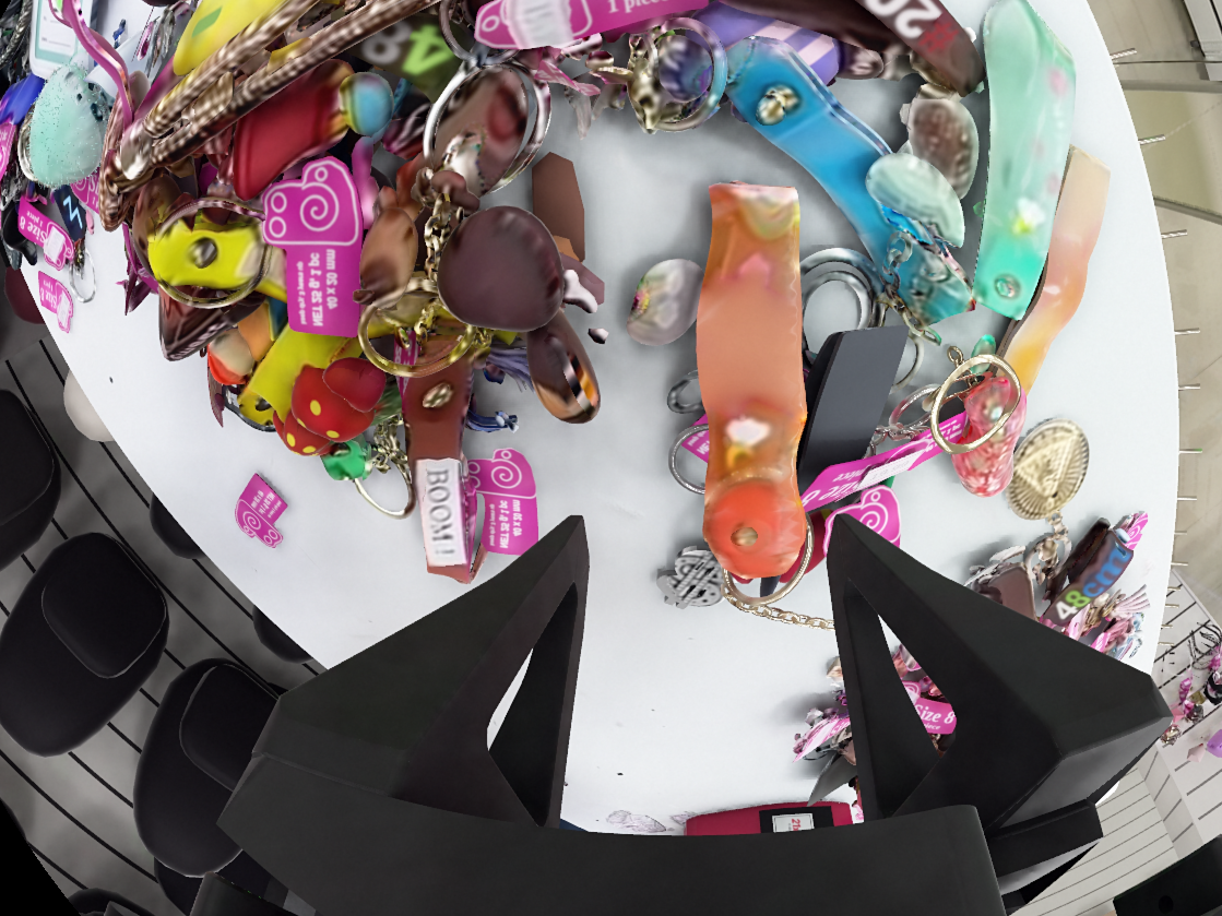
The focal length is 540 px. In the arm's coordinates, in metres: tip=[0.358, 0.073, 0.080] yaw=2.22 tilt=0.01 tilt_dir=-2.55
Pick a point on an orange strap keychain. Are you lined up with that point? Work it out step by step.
Orange strap keychain: at (737, 514)
Spot straight below the gripper: (702, 406)
Offset right in the picture ≈ 0.008 m
Offset up in the picture ≈ -0.009 m
Picture right, in the arm's axes = (cos(yaw), sin(yaw)) = (cos(2.22), sin(2.22)) = (-0.605, 0.797)
Picture up, in the arm's axes = (-sin(yaw), cos(yaw)) = (-0.797, -0.605)
Move = offset right × picture right + offset up × picture up = 0.008 × (-0.605, 0.797) + (-0.009) × (-0.797, -0.605) = (0.002, 0.012) m
Target = tip + move = (0.358, 0.073) + (0.002, 0.012) = (0.360, 0.085) m
Length of the move = √(0.002² + 0.012²) = 0.012 m
Lined up (within 0.02 m)? 0.012 < 0.02, so yes
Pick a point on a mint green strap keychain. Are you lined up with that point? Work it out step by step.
Mint green strap keychain: at (1018, 147)
Spot straight below the gripper: (702, 406)
Offset right in the picture ≈ 0.083 m
Offset up in the picture ≈ 0.086 m
Picture right, in the arm's axes = (cos(yaw), sin(yaw)) = (cos(2.22), sin(2.22)) = (-0.605, 0.797)
Picture up, in the arm's axes = (-sin(yaw), cos(yaw)) = (-0.797, -0.605)
Move = offset right × picture right + offset up × picture up = 0.083 × (-0.605, 0.797) + 0.086 × (-0.797, -0.605) = (-0.119, 0.014) m
Target = tip + move = (0.358, 0.073) + (-0.119, 0.014) = (0.239, 0.087) m
Length of the move = √((-0.119)² + 0.014²) = 0.120 m
Lined up (within 0.02 m)? 0.120 ≥ 0.02, so no
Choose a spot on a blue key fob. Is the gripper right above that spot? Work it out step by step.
Blue key fob: at (823, 134)
Spot straight below the gripper: (702, 406)
Offset right in the picture ≈ 0.027 m
Offset up in the picture ≈ 0.082 m
Picture right, in the arm's axes = (cos(yaw), sin(yaw)) = (cos(2.22), sin(2.22)) = (-0.605, 0.797)
Picture up, in the arm's axes = (-sin(yaw), cos(yaw)) = (-0.797, -0.605)
Move = offset right × picture right + offset up × picture up = 0.027 × (-0.605, 0.797) + 0.082 × (-0.797, -0.605) = (-0.082, -0.028) m
Target = tip + move = (0.358, 0.073) + (-0.082, -0.028) = (0.276, 0.045) m
Length of the move = √((-0.082)² + (-0.028)²) = 0.087 m
Lined up (within 0.02 m)? 0.087 ≥ 0.02, so no
